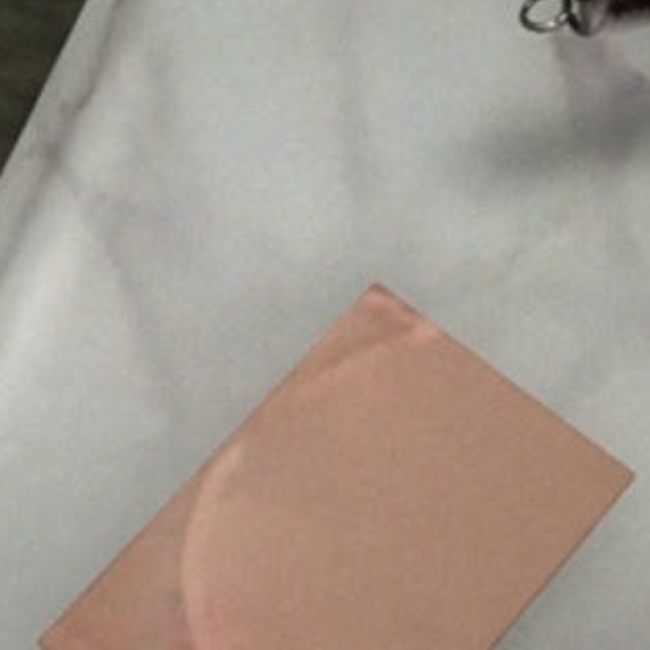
Prompt: Estimate the camera's range to the spot at [405, 618]. (in centimetres) Roughly is fine.
Response: 21 cm

Prompt: How far is the spot at [611, 432] located from the spot at [446, 632]? (in centimetres) Roughly is fine.
Response: 9 cm

Prompt: Is the light pink block near [424, 490] less than 30 cm out from the lens? (yes/no)
Response: Yes

Prompt: I'm trying to figure out if the spot at [401, 314] or the spot at [36, 615] is closer to the camera. Which?
Response: The spot at [401, 314]

